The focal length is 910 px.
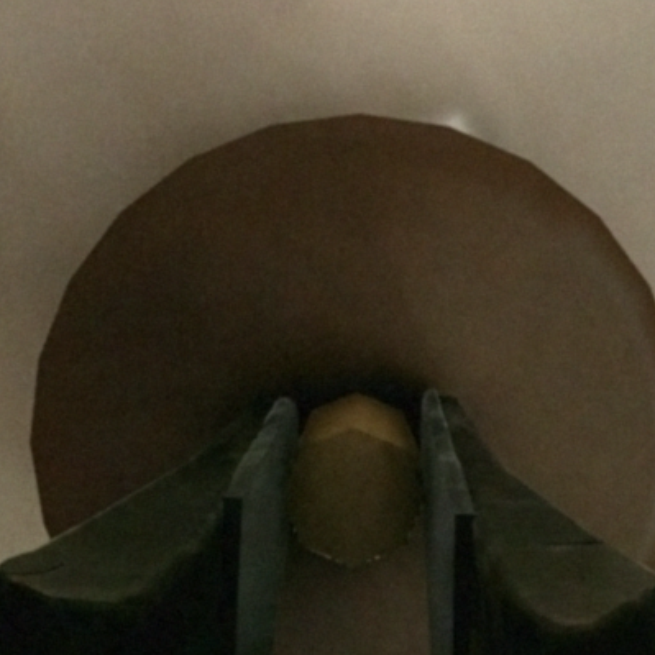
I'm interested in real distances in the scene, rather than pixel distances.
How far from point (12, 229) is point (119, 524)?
141 millimetres

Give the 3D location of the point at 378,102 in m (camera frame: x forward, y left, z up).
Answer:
(0.204, -0.012, 0.052)

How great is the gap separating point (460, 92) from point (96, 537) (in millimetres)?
147

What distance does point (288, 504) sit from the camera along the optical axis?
0.450ft

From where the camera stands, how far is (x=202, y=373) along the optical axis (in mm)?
155

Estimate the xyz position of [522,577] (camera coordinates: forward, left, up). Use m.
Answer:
(0.077, -0.016, -0.021)

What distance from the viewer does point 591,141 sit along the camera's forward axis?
206mm

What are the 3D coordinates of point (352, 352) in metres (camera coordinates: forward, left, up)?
(0.153, -0.004, -0.004)

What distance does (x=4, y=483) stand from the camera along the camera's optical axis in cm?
23.3

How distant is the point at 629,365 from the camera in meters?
0.15

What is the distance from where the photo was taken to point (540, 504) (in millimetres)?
97

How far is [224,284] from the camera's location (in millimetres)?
152

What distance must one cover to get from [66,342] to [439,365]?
63 mm

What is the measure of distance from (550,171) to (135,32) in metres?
0.10

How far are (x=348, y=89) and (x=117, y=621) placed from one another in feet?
0.53

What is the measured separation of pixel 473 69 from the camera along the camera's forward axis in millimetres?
202

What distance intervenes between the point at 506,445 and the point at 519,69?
0.09 metres

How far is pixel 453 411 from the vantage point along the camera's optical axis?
0.14 meters
